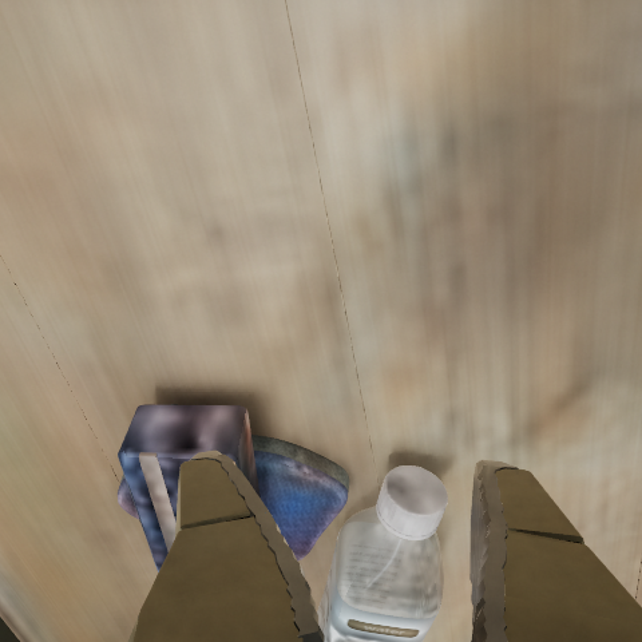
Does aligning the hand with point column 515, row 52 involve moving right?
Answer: yes
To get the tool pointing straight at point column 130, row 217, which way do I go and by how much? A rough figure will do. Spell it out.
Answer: nine centimetres to the left and seven centimetres up
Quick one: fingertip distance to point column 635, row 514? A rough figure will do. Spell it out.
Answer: twenty-five centimetres
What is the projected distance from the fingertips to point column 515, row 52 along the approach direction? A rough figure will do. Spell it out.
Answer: seven centimetres
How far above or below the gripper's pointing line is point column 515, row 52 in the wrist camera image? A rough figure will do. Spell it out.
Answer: thirteen centimetres up
